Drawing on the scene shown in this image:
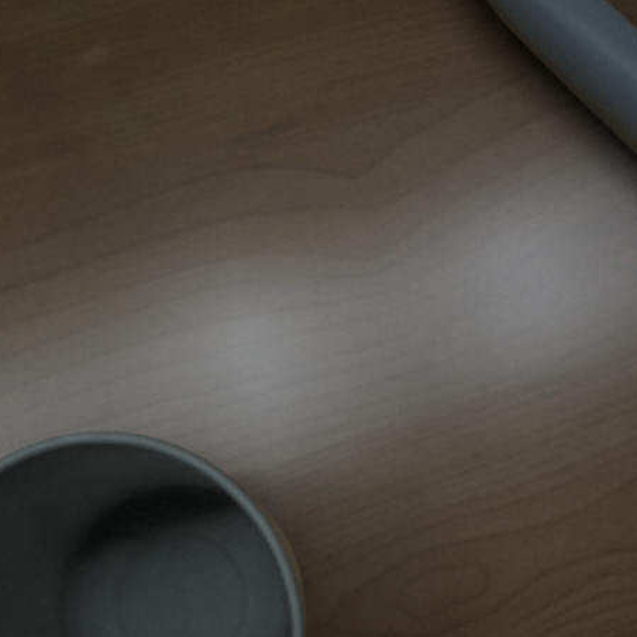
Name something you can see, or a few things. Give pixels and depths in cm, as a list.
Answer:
- white electric toothbrush (555, 20): 28.5 cm

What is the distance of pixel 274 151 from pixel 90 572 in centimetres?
12.8

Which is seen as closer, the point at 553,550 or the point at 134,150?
the point at 553,550

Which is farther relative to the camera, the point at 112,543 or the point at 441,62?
the point at 441,62

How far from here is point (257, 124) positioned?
0.305 m

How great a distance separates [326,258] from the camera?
29.7 cm

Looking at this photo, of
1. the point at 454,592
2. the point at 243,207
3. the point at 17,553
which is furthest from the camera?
the point at 243,207

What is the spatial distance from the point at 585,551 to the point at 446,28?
0.154 meters

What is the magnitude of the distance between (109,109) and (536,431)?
6.06 inches

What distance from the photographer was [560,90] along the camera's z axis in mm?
305

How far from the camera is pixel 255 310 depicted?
0.295 m

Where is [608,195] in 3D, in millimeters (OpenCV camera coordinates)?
(82, -35, 299)

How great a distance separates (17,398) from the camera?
0.291 metres

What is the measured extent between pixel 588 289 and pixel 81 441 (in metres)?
0.160

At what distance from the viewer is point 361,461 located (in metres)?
0.286

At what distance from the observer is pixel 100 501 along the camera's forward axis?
26.3 cm

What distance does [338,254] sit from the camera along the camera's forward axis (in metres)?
0.297

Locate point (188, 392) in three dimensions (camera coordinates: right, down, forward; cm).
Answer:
(-3.6, 2.1, 29.1)
